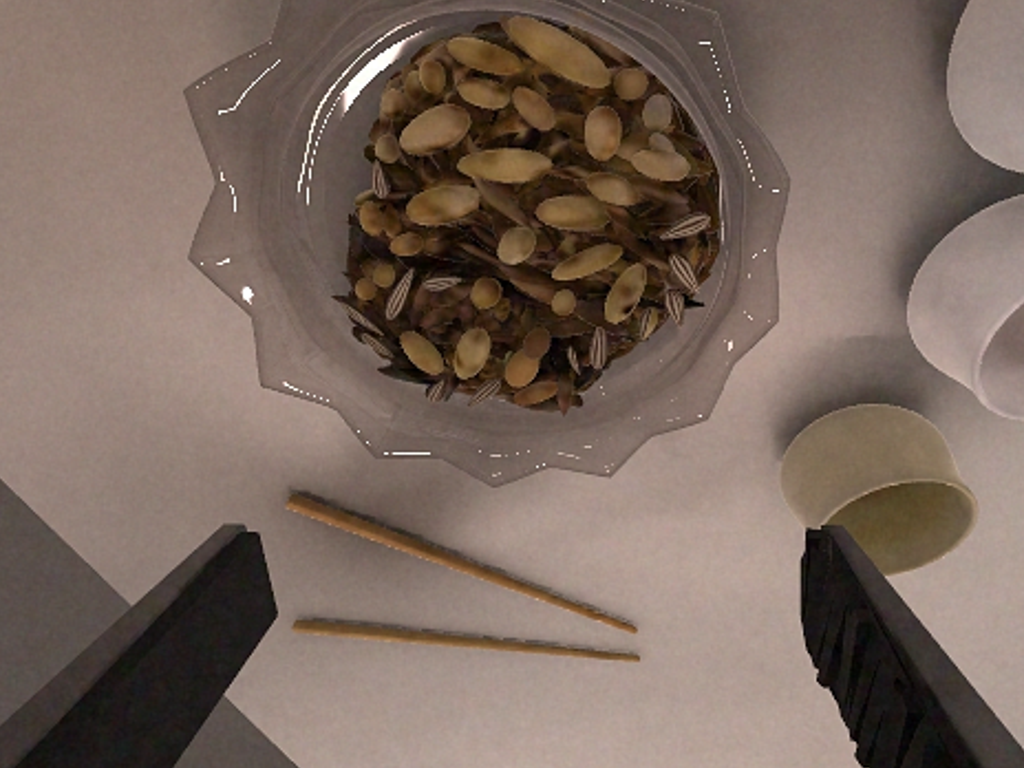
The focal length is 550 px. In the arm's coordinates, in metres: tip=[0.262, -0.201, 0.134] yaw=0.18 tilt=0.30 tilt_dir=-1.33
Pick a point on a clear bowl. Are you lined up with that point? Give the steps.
Clear bowl: pixel (312, 100)
Where the gripper would land: (553, 275)
Gap right in the image ≈ -0.075 m
Gap up in the image ≈ 0.053 m
Image right, in the arm's axes = (cos(yaw), sin(yaw)) = (cos(0.18), sin(0.18)) = (0.984, 0.179)
Image up, in the arm's axes = (-sin(yaw), cos(yaw)) = (-0.179, 0.984)
Move = gap right * image right + gap up * image up = -0.075 * (0.984, 0.179) + 0.053 * (-0.179, 0.984) = (-0.083, 0.039) m
New position = tip + move = (0.262, -0.201) + (-0.083, 0.039) = (0.179, -0.162) m
Distance to move = sqrt((-0.083)^2 + 0.039^2) = 0.092 m
Lined up (within 0.02 m)? 0.092 >= 0.02, so no
